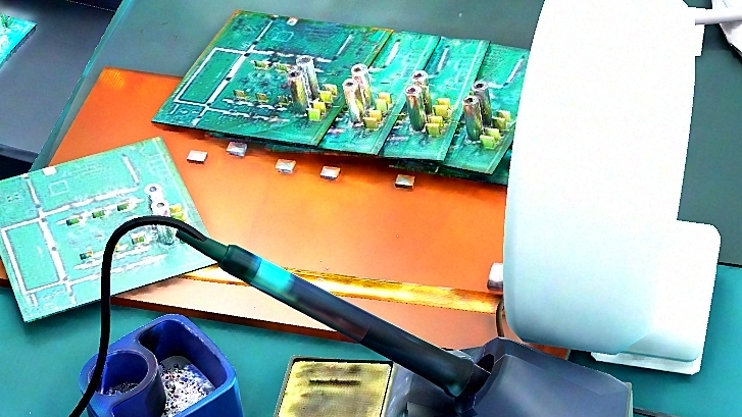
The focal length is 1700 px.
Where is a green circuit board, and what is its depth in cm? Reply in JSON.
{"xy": [244, 66], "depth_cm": 115.7}
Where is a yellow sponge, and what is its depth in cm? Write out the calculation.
Pixel: (338, 393)
Edges: (279, 407), (381, 412)
Span in pixels = sqrt((381 - 279)**2 + (412 - 407)**2) = 102 px
Real span ~ 5.8 cm
Depth = focal length * real span / span in pixels = 1700 * 5.8 / 102 = 96.7 cm
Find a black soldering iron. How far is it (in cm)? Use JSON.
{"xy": [437, 359], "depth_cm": 89.5}
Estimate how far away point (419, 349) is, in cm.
89.1
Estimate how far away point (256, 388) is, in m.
0.99
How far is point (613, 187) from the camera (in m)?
0.83
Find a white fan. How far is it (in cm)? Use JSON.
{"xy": [584, 177], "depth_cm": 83.5}
